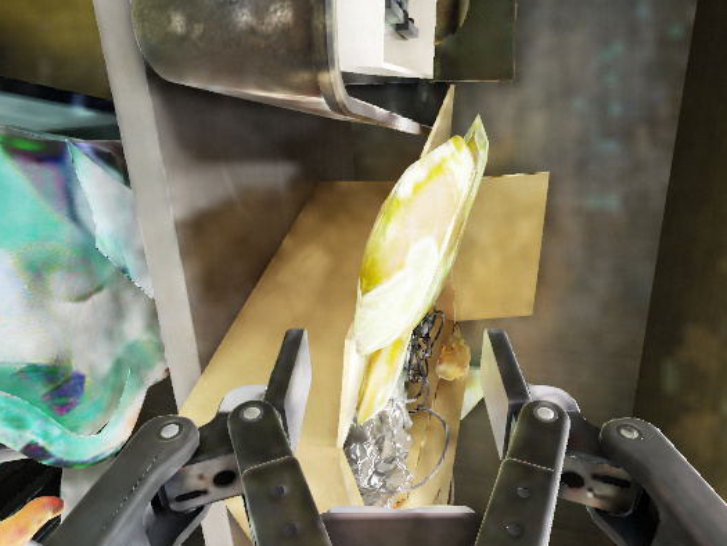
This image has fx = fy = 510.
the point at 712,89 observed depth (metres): 0.43
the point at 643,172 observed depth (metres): 0.56
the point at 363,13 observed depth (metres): 0.24
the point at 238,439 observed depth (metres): 0.12
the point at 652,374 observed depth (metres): 0.57
